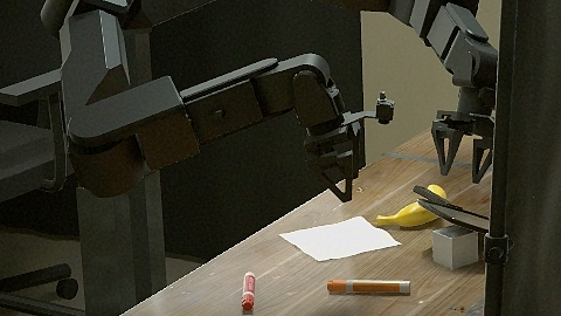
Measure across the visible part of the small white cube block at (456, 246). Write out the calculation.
True size ≈ 7.1 cm
Edge pixels: (432, 246), (478, 246)
Size in pixels = 478 - 432 = 46 px
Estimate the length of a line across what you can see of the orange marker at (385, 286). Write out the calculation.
True size ≈ 9.7 cm
Edge pixels: (345, 286), (410, 286)
Size in pixels = 410 - 345 = 65 px
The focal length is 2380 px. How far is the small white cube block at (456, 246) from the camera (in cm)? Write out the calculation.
Depth = focal length × true size / size in pixels = 2380 × 7.1 / 46 = 367.3 cm
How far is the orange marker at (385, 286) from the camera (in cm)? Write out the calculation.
Depth = focal length × true size / size in pixels = 2380 × 9.7 / 65 = 355.2 cm
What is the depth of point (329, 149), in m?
3.560
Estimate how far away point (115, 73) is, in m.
3.541
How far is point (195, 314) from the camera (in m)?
3.526
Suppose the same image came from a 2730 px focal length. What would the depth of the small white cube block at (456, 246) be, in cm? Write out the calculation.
Depth = focal length × true size / size in pixels = 2730 × 7.1 / 46 = 421.4 cm
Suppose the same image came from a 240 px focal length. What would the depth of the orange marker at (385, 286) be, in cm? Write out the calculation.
Depth = focal length × true size / size in pixels = 240 × 9.7 / 65 = 35.8 cm
